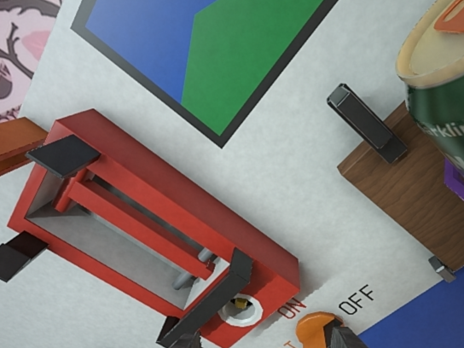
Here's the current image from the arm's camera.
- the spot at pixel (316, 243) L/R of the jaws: right
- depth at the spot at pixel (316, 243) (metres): 0.220
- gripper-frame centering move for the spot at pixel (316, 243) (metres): right by 0.036; down by 0.035
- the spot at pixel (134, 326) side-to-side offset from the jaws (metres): left by 0.120
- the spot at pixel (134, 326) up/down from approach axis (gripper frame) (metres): down by 0.128
